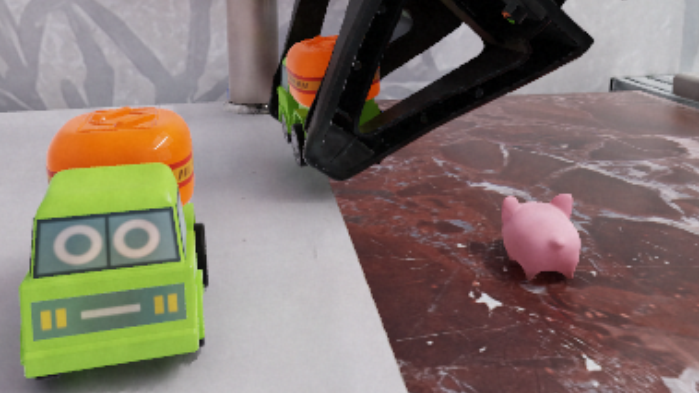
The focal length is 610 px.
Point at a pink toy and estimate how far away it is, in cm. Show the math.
Location: (539, 248)
Opposite edges: (503, 238), (578, 235)
Apparent size = √((578 − 503)² + (238 − 235)²) = 75 px
Real size ≈ 3.2 cm
Depth = focal length × real size / apparent size = 610 × 3.2 / 75 = 26.0 cm
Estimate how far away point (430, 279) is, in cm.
26.3
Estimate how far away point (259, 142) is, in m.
0.232
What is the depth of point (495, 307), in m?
0.241
